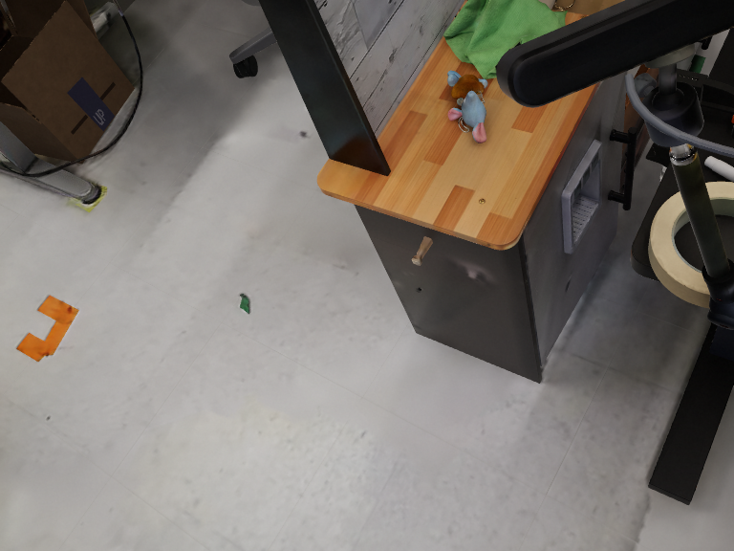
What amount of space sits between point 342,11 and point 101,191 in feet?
4.314

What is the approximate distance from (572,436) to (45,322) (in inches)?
50.58

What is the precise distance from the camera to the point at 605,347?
53.07 inches

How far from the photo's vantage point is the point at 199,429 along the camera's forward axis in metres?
1.494

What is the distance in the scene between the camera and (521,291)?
1041 mm

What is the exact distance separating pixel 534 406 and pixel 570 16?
27.36 inches

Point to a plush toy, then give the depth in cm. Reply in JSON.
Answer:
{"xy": [475, 108], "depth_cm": 92.6}

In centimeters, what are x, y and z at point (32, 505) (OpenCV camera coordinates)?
(-71.6, 49.3, 150.8)

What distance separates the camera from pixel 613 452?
1.249m

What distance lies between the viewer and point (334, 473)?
4.484ft

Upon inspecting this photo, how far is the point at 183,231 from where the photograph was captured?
5.878 ft

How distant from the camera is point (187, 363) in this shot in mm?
1584

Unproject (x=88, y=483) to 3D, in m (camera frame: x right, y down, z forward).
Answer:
(-0.594, 0.443, 1.499)

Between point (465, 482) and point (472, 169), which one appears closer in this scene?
point (472, 169)

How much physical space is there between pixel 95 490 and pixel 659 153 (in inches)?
50.91

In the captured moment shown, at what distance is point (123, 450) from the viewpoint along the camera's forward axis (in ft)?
4.977

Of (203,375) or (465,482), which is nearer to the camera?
(465,482)

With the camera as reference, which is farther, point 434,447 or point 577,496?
point 434,447
